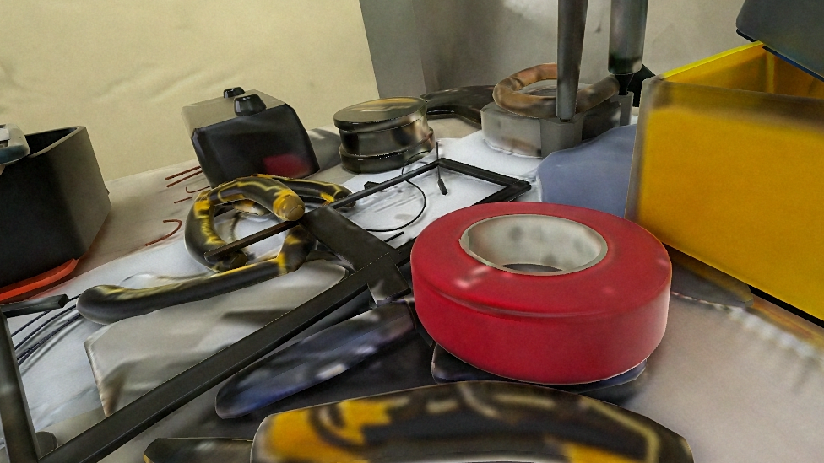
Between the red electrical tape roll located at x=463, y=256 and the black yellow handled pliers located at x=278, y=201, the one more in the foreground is the red electrical tape roll.
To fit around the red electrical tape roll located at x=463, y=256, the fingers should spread 62 mm.
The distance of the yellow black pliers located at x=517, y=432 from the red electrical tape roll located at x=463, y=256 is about 41 mm.
